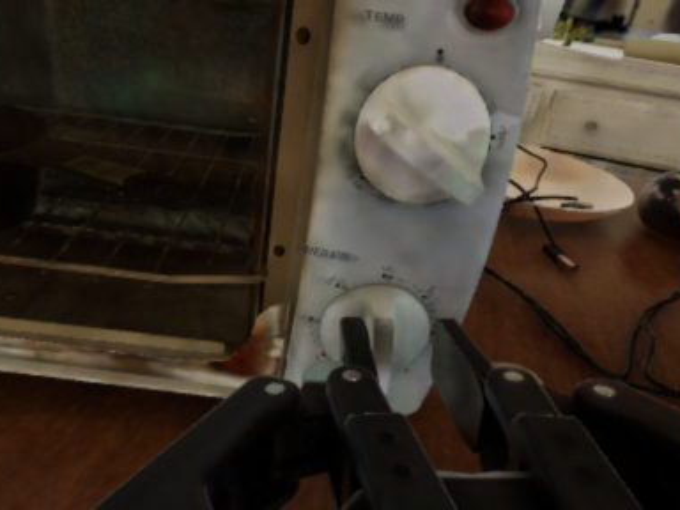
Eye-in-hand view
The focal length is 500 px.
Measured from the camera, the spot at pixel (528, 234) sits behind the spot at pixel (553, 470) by 0.38 meters.
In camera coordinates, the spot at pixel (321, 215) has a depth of 0.17 meters.
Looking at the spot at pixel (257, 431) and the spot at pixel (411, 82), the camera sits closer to the spot at pixel (257, 431).
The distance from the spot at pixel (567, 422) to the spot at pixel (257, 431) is 0.06 meters.
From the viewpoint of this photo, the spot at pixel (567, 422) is 0.10 meters away.
